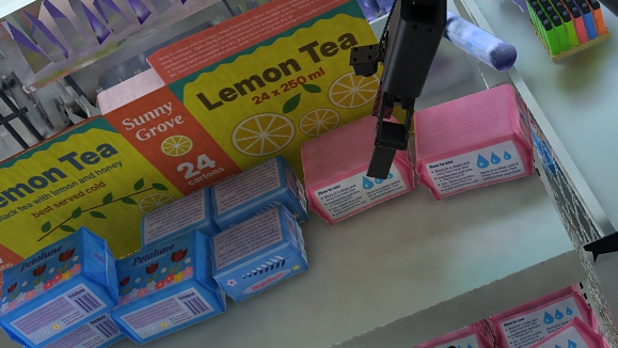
(1) Work out how far the stacked blue pack near [86, 281] is from the camera's viewpoint. Answer in cm.
Solution: 108.7 cm
(2) 140 cm — is the pink pad pack near [502, 151] closer than that to the camera? Write 1 for yes and 0 for no.
Solution: 1
(3) how far away is the green lighter near [566, 15] from the camera in this shot
Answer in cm.
Solution: 106.7 cm
(4) I'm wondering how far pixel [455, 170] is from pixel [197, 95]. Answer in cm.
Solution: 34.0 cm
(5) Quick one: depth of pixel [38, 335], in cm?
Solution: 112.4 cm
(6) Could you check if pixel [345, 194] is closer to the camera than 200 cm? Write 1 for yes and 0 for no.
Solution: 1
(7) How far does pixel [197, 95] lie from the point of view of this shot, in cm?
Solution: 108.5 cm
